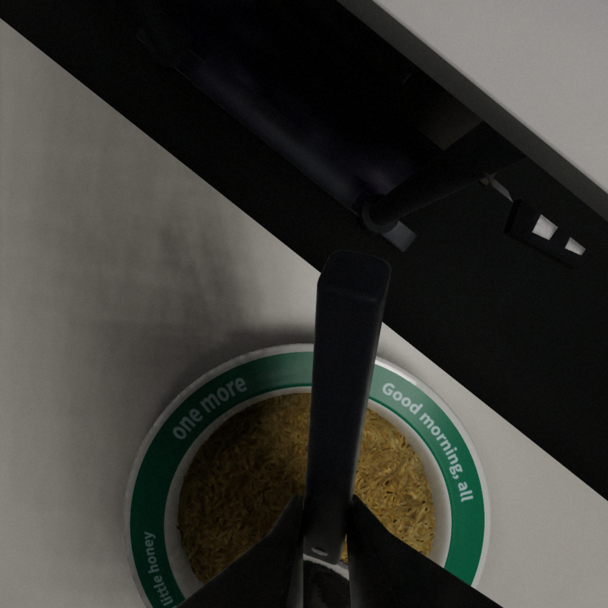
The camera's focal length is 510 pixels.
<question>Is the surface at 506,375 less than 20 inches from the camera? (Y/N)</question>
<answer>N</answer>
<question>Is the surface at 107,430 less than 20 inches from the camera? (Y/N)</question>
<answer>Y</answer>
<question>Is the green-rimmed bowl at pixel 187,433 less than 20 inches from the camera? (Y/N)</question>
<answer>Y</answer>
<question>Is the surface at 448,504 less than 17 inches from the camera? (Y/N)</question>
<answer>Y</answer>
